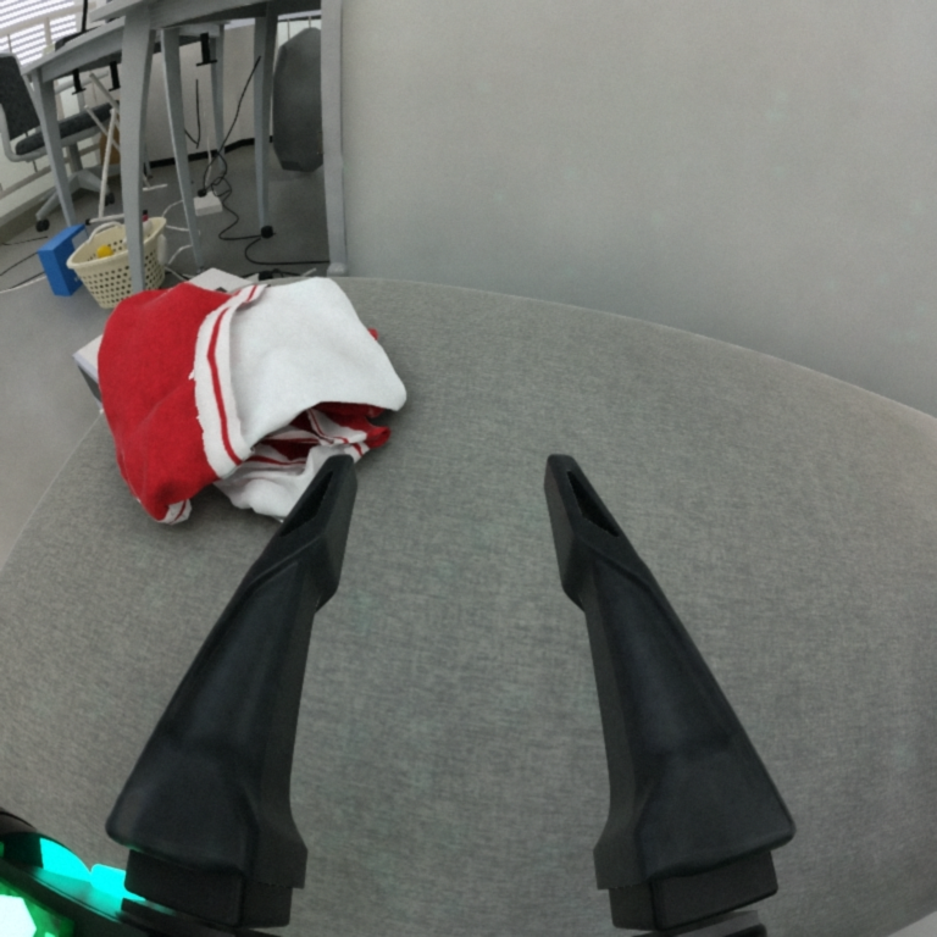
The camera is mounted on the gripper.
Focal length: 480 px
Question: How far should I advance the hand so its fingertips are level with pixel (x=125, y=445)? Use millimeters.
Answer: Estimated 86 millimeters.

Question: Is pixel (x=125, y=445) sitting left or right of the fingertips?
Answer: Left!

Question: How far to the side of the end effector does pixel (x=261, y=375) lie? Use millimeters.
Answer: Just about 94 millimeters to the left.

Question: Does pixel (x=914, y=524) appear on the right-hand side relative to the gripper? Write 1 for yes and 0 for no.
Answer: 1

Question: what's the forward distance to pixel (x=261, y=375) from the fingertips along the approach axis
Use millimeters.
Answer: Close to 118 millimeters.

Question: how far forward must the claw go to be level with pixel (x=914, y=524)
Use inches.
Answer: 3.4 inches.

